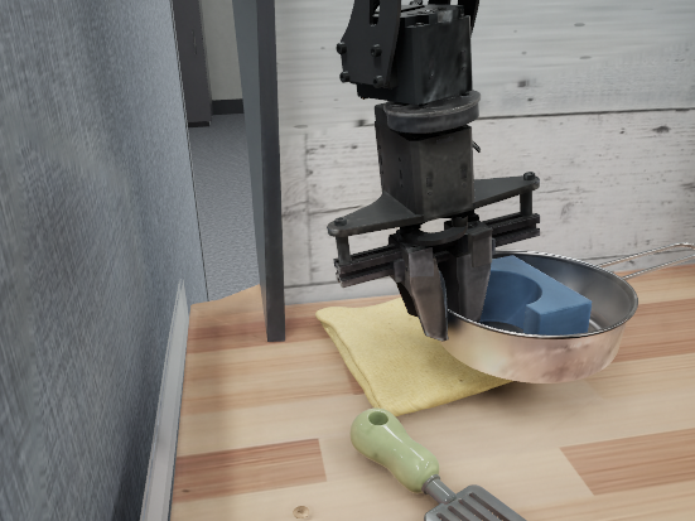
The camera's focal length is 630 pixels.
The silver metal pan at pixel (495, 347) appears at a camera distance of 28.1 centimetres.
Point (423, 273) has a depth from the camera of 27.7 centimetres.
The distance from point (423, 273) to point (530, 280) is 6.8 centimetres.
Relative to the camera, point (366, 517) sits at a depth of 25.7 centimetres.
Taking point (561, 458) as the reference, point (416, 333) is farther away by 9.2 centimetres.
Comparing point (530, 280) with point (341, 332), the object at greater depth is point (341, 332).
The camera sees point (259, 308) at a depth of 42.8 centimetres.
